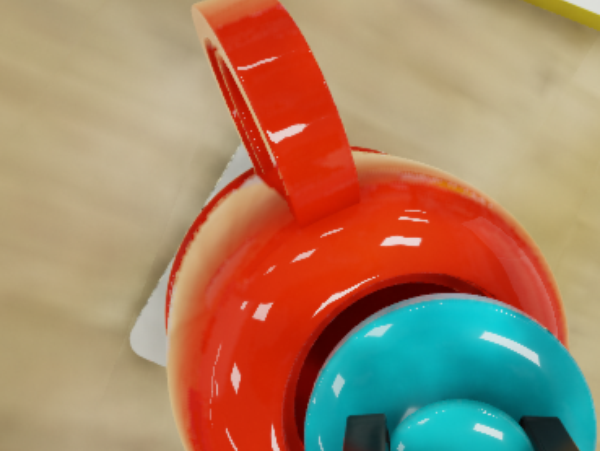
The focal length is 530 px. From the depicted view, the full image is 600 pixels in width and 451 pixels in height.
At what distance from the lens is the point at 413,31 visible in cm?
19.7

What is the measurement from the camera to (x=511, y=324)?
9.0 centimetres

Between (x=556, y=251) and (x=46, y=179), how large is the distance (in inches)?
7.83

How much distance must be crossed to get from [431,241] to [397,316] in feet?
0.067

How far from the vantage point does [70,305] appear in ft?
0.629

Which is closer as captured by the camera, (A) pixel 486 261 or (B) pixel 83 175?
(A) pixel 486 261

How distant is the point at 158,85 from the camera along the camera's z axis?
0.612 ft

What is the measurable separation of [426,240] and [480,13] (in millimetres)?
135

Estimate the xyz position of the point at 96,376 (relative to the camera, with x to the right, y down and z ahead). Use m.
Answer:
(-0.069, 0.053, 0.196)

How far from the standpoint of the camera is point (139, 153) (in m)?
0.189

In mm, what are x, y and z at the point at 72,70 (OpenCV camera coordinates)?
(-70, -49, 182)

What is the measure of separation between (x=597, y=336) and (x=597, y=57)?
0.126 meters

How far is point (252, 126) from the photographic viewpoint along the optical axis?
146mm

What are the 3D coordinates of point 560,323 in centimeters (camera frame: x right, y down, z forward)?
(6.2, 2.3, 11.7)

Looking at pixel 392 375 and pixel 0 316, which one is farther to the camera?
pixel 0 316

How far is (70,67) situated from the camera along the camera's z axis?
0.597 ft

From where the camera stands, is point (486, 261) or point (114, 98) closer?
point (486, 261)

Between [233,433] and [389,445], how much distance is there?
0.036 meters

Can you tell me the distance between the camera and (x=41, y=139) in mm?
184

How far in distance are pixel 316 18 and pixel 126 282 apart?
0.373 ft

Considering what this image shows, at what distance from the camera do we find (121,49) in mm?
184
